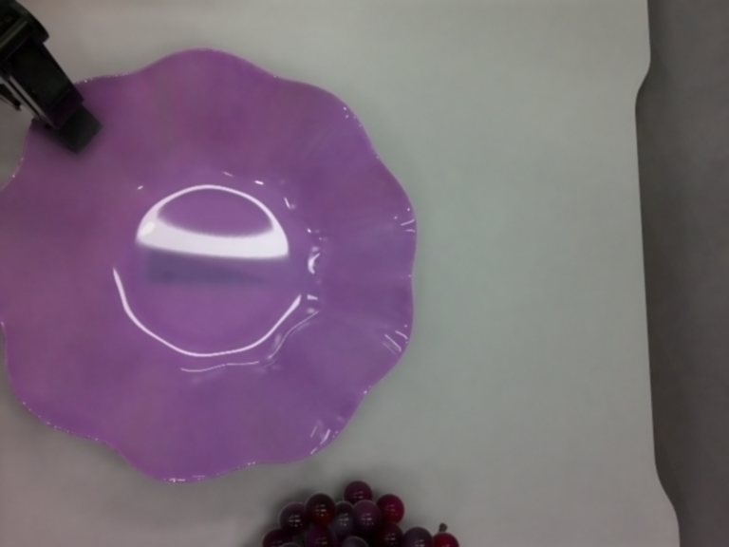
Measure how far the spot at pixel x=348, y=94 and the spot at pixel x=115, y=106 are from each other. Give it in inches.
6.6 inches
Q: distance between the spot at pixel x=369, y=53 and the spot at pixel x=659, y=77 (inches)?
11.4 inches
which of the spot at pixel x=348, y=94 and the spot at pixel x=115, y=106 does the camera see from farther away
the spot at pixel x=348, y=94
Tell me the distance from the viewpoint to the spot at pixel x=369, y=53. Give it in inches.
16.4 inches
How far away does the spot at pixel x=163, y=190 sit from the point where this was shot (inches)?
13.4 inches
